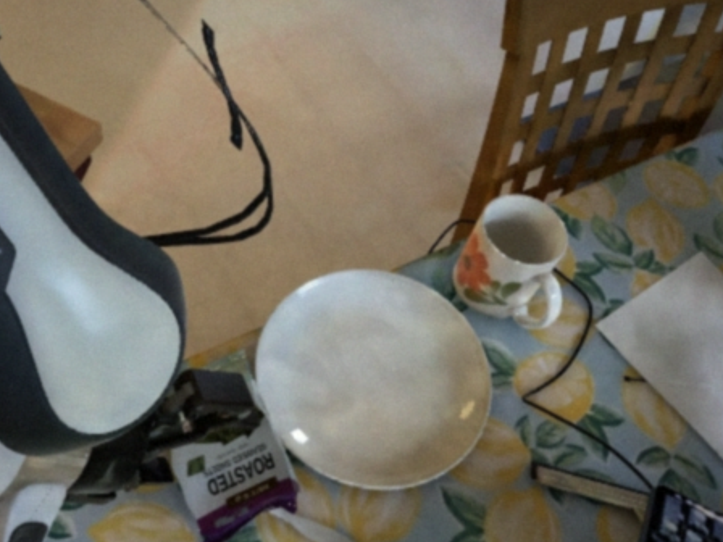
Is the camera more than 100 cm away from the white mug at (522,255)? Nope
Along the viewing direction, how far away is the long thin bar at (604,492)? About 67.1 cm
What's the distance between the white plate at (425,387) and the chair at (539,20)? About 41.3 cm
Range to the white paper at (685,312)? About 80.9 cm
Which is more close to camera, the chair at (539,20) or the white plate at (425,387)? The white plate
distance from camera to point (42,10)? About 198.1 cm
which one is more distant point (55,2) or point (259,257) Point (55,2)
